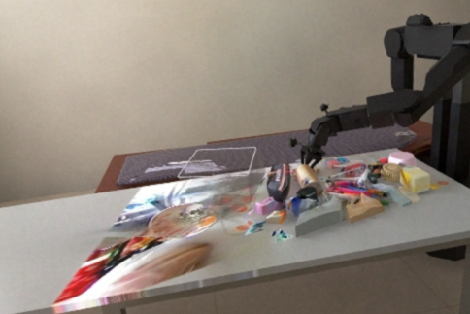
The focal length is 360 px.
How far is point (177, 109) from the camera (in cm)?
251.7
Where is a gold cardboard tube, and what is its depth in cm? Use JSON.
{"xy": [305, 178], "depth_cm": 128.4}
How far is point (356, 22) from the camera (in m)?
2.525
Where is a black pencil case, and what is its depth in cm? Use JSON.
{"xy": [279, 185], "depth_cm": 125.7}
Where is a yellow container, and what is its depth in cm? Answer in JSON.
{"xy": [419, 181], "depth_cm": 120.4}
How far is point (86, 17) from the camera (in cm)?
227.1
